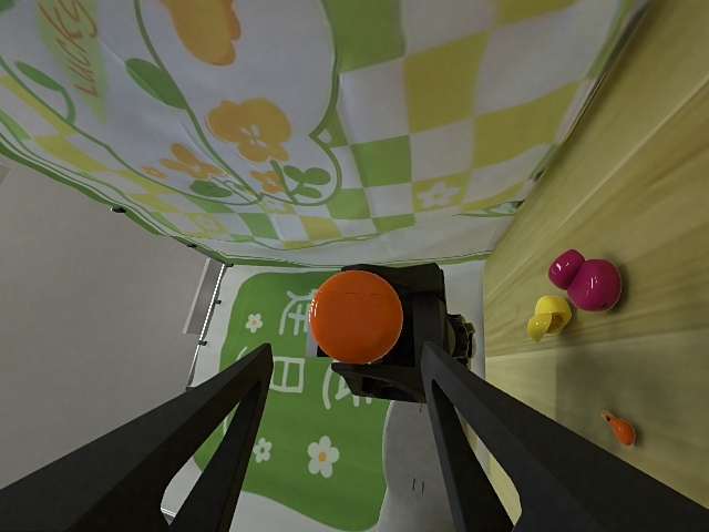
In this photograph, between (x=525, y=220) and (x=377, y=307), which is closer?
(x=377, y=307)

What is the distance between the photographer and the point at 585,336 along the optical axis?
25.7 centimetres

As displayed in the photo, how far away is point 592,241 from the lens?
25.4 centimetres

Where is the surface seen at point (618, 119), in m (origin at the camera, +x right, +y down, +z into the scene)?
(0.234, -0.130, 0.226)

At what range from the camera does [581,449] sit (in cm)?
4.7

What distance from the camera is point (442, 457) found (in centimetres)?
8.6

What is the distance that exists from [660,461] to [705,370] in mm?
75

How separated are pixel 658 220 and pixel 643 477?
231 millimetres

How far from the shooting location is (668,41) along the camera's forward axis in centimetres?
18.1

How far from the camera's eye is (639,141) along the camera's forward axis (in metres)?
0.202

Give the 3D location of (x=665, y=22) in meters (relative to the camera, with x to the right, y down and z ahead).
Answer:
(0.225, -0.176, 0.184)

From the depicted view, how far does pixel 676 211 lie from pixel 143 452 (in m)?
0.291

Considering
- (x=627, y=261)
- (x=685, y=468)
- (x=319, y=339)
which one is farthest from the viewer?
(x=627, y=261)

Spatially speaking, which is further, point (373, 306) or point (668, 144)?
point (668, 144)

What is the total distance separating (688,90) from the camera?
16.5 cm

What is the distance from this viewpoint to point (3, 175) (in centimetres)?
108.4

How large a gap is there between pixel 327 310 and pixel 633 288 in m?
0.246
